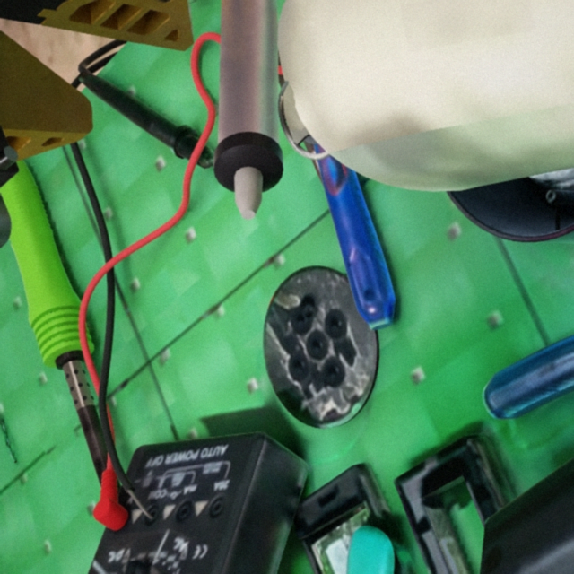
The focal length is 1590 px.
Find the real distance, not the image one, between the blue screwdriver seen at (520, 387) and the black open casing seen at (478, 469). Give it in inches. Use a full sentence.
The black open casing seen at (478, 469) lies at a distance from the blue screwdriver seen at (520, 387) of about 1.6 inches.
What distance is there between the black test probe seen at (168, 133) and the spot at pixel (259, 68) in inches? Use a full sentence.
Measured in 3D, the distance from the black test probe seen at (168, 133) to the spot at pixel (259, 68) is 9.0 inches.
How far does the spot at pixel (152, 542) lie from the point of view of this shot in inches? Use a full sentence.
Seen from the camera, the spot at pixel (152, 542) lies at a depth of 27.3 inches.
Relative to the camera, is the spot at pixel (259, 68) nearer than the black open casing seen at (478, 469)?
Yes.
Which one is less deep in the scene, the blue screwdriver seen at (520, 387) or the spot at pixel (204, 131)? Use a full sentence.
Of the spot at pixel (204, 131) and the blue screwdriver seen at (520, 387), the one nearer the lens is the blue screwdriver seen at (520, 387).
Can you tell how far the black test probe seen at (168, 133) is from the camera in inches? Use a full sentence.
The estimated depth of the black test probe seen at (168, 133) from the camera is 29.6 inches.
Say the depth of the spot at pixel (131, 7). Give it in inches. Use a full sentence.
The spot at pixel (131, 7) sits 17.6 inches from the camera.
Tell which is farther away: the spot at pixel (526, 359) or the spot at pixel (294, 53). Use a full sentence.
Comparing how far the spot at pixel (526, 359) and the spot at pixel (294, 53) are from the camera, the farther is the spot at pixel (526, 359).
